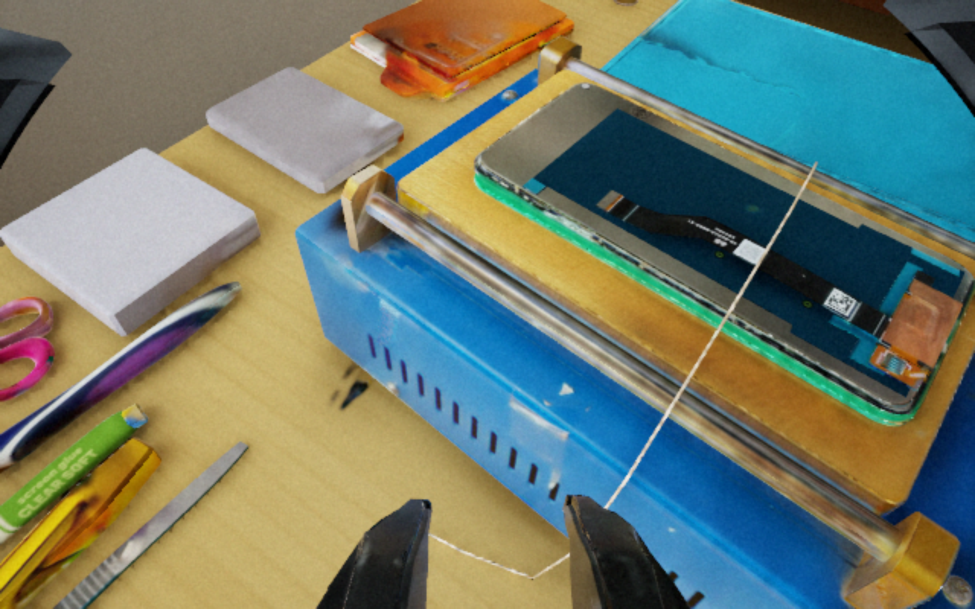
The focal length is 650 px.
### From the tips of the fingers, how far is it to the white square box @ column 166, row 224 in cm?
30.3 cm

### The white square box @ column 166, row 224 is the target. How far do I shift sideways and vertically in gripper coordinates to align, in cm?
17.4 cm left; 1.4 cm down

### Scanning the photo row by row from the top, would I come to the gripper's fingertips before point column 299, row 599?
yes

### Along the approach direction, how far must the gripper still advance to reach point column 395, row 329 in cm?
13.9 cm

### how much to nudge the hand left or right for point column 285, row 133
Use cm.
13.0 cm left

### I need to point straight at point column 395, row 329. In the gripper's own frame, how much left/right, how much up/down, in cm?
3.8 cm left; 2.8 cm down

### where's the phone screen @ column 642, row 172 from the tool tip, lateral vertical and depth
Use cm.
5.6 cm right; 3.2 cm up; 14.8 cm forward

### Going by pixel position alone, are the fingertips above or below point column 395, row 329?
below

